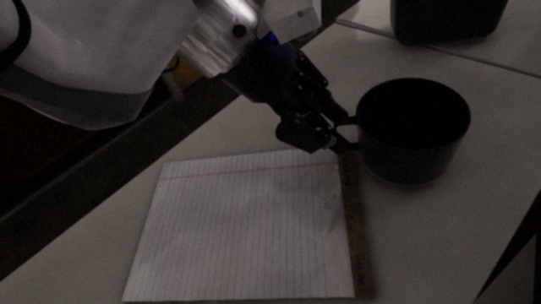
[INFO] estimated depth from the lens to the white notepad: 45 centimeters
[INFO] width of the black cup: 14 centimeters
